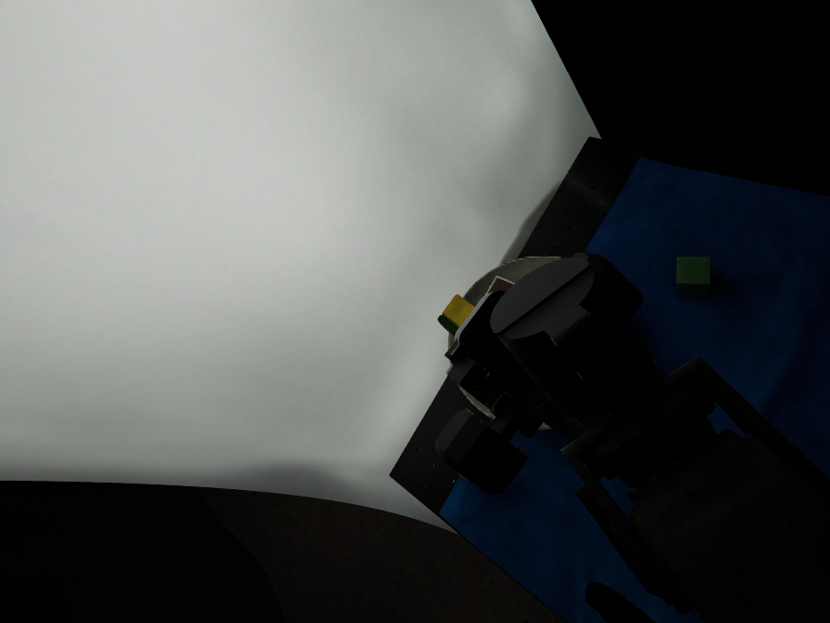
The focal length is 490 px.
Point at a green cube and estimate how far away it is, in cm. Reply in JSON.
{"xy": [698, 271], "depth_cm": 48.9}
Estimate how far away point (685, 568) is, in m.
0.183
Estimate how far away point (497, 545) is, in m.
0.500
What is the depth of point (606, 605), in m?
0.443
